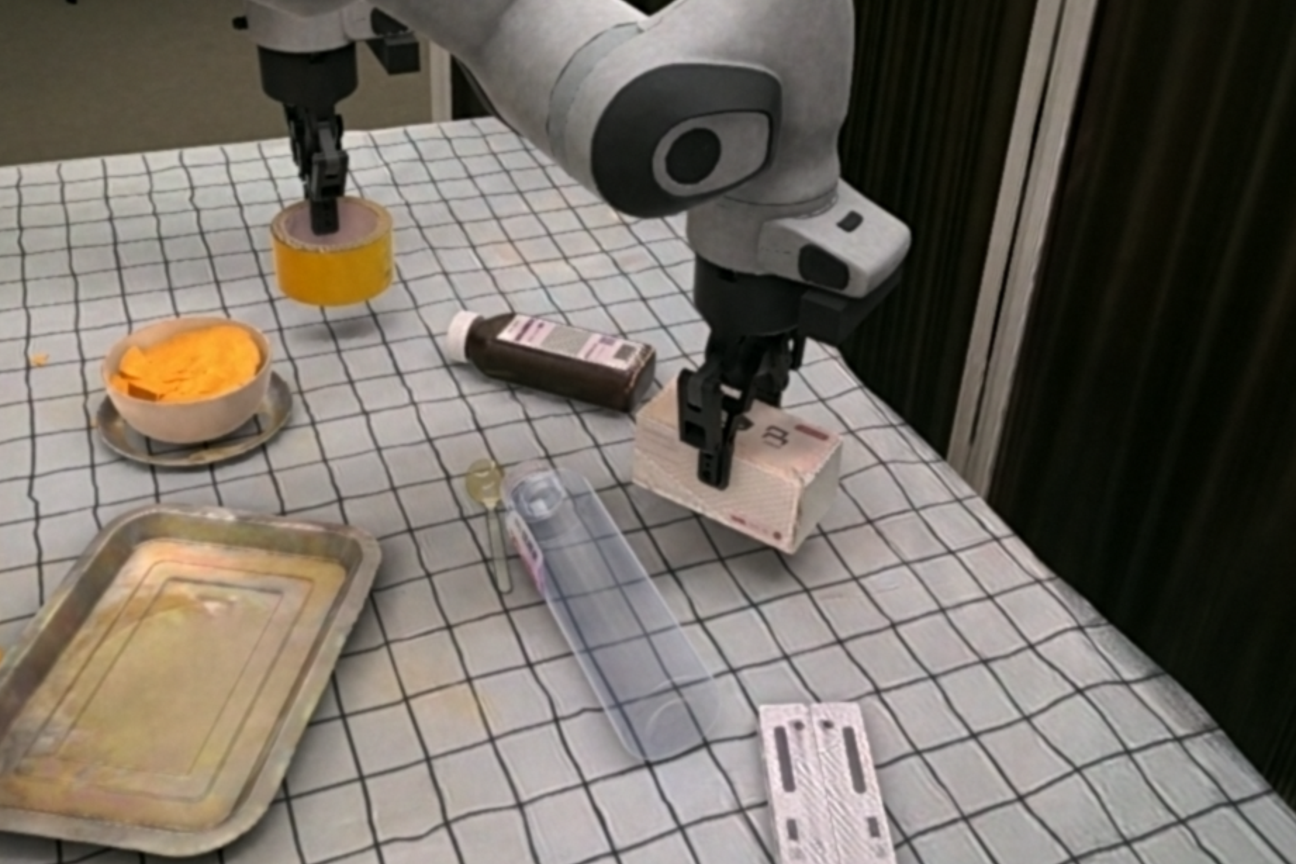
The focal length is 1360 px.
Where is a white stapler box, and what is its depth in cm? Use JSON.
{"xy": [777, 479], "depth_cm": 86.3}
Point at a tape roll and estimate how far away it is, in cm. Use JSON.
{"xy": [331, 283], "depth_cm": 108.7}
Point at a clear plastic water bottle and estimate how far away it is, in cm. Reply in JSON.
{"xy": [557, 535], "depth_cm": 85.4}
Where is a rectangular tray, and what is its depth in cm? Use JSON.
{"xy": [82, 705], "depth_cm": 78.3}
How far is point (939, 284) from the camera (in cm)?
141.6
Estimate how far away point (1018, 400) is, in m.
1.337
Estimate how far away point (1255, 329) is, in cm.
123.1
